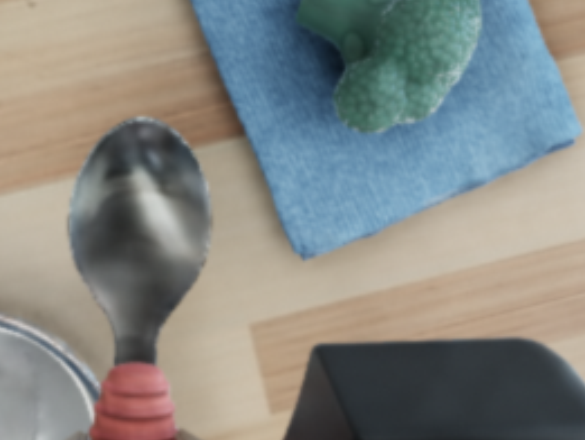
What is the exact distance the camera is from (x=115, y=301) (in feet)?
0.508

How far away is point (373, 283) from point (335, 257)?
0.015m

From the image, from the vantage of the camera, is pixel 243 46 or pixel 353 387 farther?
pixel 243 46

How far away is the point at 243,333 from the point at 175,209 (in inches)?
3.29

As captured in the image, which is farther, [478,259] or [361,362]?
[478,259]

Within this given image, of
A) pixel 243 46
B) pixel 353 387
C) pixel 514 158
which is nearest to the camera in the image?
pixel 353 387

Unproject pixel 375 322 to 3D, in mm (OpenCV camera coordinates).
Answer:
(25, 33, 240)

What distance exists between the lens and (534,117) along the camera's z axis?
0.241 metres

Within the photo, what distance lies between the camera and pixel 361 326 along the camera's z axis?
0.239 metres

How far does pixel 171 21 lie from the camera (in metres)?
0.220

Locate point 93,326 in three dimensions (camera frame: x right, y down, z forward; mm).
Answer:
(-64, 34, 218)

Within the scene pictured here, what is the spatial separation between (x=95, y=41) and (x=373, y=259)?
115 mm

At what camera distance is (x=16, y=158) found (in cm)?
21.0

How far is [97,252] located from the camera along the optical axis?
0.505 ft

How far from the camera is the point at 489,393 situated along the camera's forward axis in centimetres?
5.4

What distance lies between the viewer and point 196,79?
0.222 meters

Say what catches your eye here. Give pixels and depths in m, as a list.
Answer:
- green vegetable [382, 39]: 0.203 m
- spoon [135, 239]: 0.156 m
